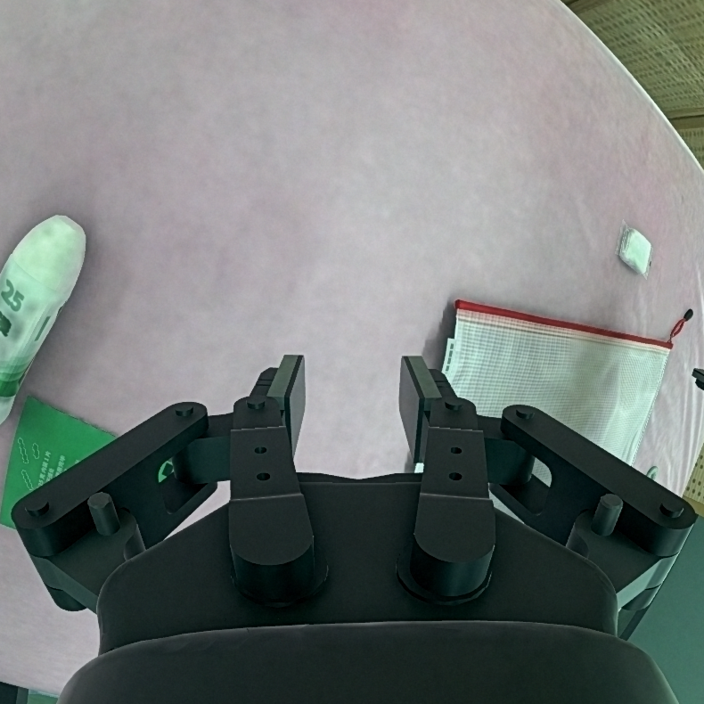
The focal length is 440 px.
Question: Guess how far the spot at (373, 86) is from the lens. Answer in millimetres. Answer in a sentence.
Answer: The spot at (373, 86) has a depth from the camera of 230 millimetres.

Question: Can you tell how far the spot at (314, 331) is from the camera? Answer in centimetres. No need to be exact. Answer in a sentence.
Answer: From where the picture was taken, the spot at (314, 331) is about 25 centimetres away.

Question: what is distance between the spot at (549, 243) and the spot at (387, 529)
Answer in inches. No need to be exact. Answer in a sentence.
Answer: The real-world distance between the spot at (549, 243) and the spot at (387, 529) is approximately 12 inches.

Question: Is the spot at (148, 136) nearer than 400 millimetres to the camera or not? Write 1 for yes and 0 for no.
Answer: 1

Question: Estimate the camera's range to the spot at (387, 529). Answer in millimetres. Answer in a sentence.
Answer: The distance between the lens and the spot at (387, 529) is 72 millimetres.

